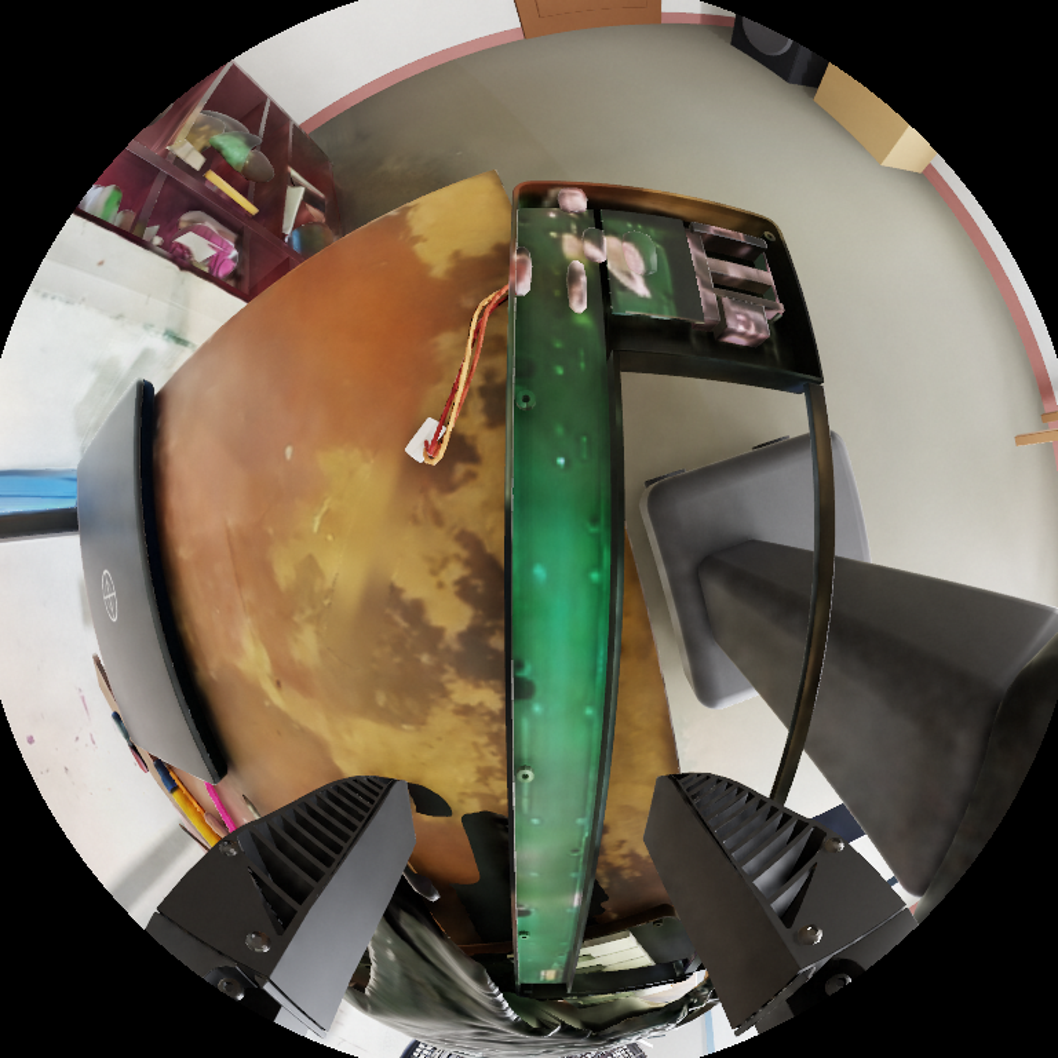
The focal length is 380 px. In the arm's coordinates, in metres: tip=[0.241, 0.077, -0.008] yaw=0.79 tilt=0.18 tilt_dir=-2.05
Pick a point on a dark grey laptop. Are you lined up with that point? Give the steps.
Dark grey laptop: at (150, 683)
Going straight down, the gripper lands at: (549, 723)
Error right in the picture ≈ -0.338 m
Error up in the picture ≈ -0.068 m (measured in the arm's xy plane; from this camera angle, the point appears above the landing spot)
Picture right, in the arm's axes = (cos(yaw), sin(yaw)) = (cos(0.79), sin(0.79)) = (0.704, 0.710)
Picture up, in the arm's axes = (-sin(yaw), cos(yaw)) = (-0.710, 0.704)
Move = error right · picture right + error up · picture up = -0.338 · (0.704, 0.710) + (-0.068) · (-0.710, 0.704) = (-0.190, -0.288) m
New position = tip + move = (0.241, 0.077) + (-0.190, -0.288) = (0.051, -0.211) m
Length of the move = √((-0.190)² + (-0.288)²) = 0.345 m
Lined up (within 0.02 m)? 0.345 ≥ 0.02, so no
